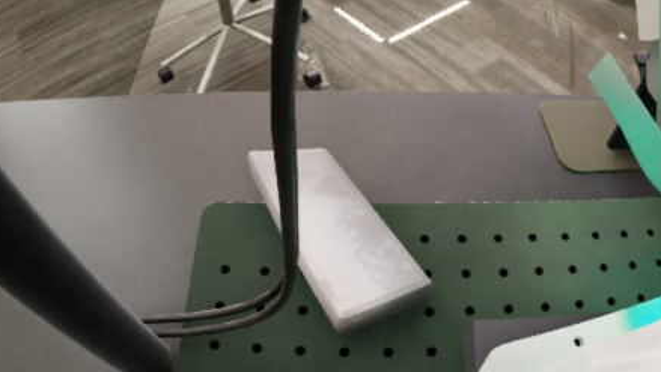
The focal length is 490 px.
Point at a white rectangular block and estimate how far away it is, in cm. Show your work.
Position in the image: (359, 243)
Endpoints: (302, 271), (376, 212)
Size in the image = sqrt((376 - 302)^2 + (271 - 212)^2) = 95 px
True size: about 5.6 cm
Distance from the camera = focal length * true size / size in the image = 490 * 5.6 / 95 = 28.9 cm
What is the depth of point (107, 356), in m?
0.214
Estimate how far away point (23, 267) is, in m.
0.143
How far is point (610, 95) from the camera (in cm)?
22.8
